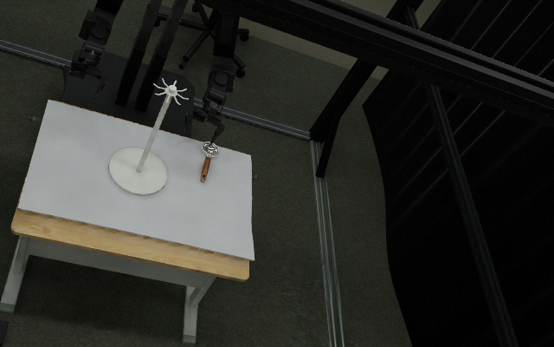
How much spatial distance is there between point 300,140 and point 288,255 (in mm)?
836

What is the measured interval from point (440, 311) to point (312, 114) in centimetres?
149.7

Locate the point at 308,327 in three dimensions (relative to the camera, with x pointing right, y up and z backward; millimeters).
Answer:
(146, -708, -2911)

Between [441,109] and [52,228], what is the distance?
1.57 metres

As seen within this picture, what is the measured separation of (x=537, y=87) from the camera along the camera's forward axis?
0.77m

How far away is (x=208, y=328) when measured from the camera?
269.3 cm

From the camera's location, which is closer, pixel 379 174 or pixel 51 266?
pixel 51 266

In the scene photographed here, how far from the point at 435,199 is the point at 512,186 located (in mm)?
526

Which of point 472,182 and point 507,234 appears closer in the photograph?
point 507,234

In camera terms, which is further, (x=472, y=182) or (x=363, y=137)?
(x=363, y=137)

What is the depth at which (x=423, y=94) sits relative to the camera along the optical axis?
358.5 centimetres

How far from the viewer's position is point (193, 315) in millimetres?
2670

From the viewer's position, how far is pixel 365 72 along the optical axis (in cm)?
334.0

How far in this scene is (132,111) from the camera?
2.95m

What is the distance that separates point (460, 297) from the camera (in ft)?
9.36

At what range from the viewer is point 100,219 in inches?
82.24

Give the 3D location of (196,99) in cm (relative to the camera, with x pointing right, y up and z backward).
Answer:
(-44.7, 41.3, -352.8)
